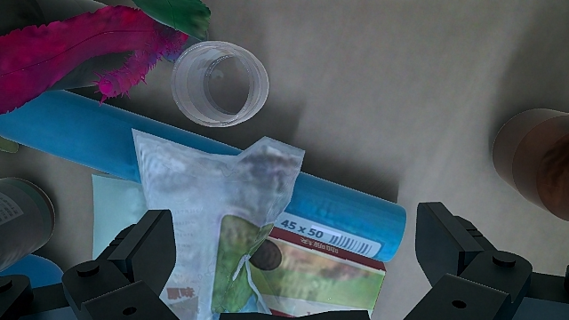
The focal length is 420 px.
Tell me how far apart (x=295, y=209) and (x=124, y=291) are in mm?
197

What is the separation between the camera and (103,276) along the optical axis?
0.332 ft

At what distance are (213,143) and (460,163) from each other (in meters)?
0.180

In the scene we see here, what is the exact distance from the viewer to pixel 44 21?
0.660 feet

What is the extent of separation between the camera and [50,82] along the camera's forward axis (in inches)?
7.96

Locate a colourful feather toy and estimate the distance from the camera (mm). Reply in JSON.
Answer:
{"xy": [146, 31], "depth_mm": 255}

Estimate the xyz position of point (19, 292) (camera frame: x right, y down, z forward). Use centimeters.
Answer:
(-6.1, 3.0, 9.6)

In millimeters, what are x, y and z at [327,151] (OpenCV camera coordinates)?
(32, -6, 315)

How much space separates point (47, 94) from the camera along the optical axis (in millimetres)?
287

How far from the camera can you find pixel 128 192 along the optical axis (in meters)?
0.301

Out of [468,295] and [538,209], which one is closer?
[468,295]

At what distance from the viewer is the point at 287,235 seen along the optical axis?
310 mm

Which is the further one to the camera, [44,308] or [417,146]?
[417,146]

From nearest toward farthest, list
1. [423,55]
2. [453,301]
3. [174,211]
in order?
[453,301]
[174,211]
[423,55]

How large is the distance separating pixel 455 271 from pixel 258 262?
0.690ft

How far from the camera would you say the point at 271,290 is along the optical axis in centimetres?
31.0

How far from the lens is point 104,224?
30.3 cm

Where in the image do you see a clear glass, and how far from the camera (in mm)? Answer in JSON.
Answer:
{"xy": [223, 100], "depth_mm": 302}

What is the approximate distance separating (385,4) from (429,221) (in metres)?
0.203
